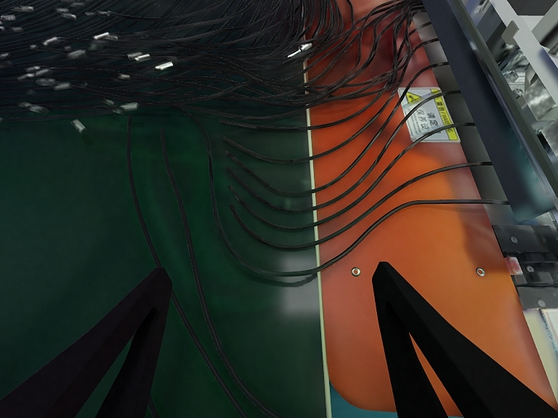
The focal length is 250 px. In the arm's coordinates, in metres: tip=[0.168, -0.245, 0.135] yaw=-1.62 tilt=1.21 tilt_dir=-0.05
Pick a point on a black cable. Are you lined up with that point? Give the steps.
Black cable: at (376, 160)
Going straight down, the gripper lands at: (274, 297)
Error right in the picture ≈ 0.098 m
Error up in the picture ≈ 0.123 m
Picture right, in the arm's axes = (cos(yaw), sin(yaw)) = (cos(-1.62), sin(-1.62)) = (-0.049, -0.999)
Picture up, in the arm's axes = (-sin(yaw), cos(yaw)) = (0.999, -0.049)
Move = error right × picture right + error up × picture up = 0.098 × (-0.049, -0.999) + 0.123 × (0.999, -0.049) = (0.118, -0.104) m
New position = tip + move = (0.168, -0.245) + (0.118, -0.104) = (0.286, -0.349) m
Distance to move = √(0.118² + (-0.104)²) = 0.157 m
Lined up (within 0.02 m)? 0.157 ≥ 0.02, so no
